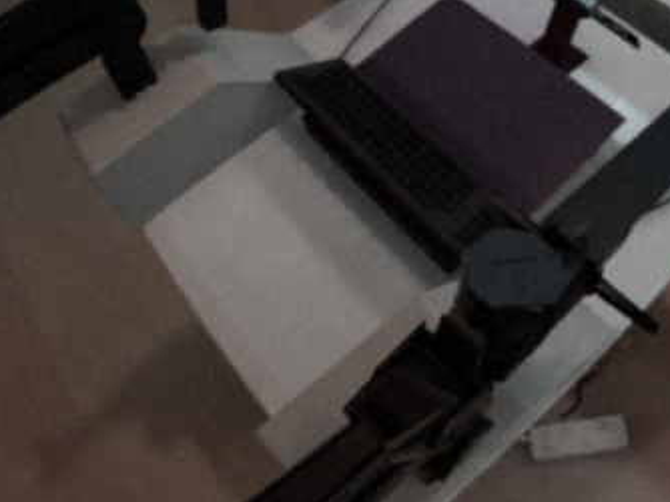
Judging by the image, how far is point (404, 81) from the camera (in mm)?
884

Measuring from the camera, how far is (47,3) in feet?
2.140

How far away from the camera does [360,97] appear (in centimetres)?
82.5

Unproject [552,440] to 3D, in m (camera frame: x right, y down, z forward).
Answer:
(0.467, 0.432, 1.308)

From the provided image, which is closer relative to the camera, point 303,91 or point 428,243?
point 428,243

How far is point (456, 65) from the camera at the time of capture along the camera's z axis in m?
0.866

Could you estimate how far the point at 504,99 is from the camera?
2.700 ft

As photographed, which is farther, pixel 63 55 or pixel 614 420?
pixel 614 420

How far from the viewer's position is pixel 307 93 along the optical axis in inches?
31.98

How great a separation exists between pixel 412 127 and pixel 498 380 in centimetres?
45.3

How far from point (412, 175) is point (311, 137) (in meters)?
0.219

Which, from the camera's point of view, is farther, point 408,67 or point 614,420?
point 614,420

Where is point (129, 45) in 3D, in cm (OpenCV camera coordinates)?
(-26.5, -24.6, 73.8)

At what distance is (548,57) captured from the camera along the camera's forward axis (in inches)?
34.18

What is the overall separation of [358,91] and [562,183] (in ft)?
0.975

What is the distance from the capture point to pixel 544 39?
2.819 ft

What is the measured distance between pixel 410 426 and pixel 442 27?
699 millimetres
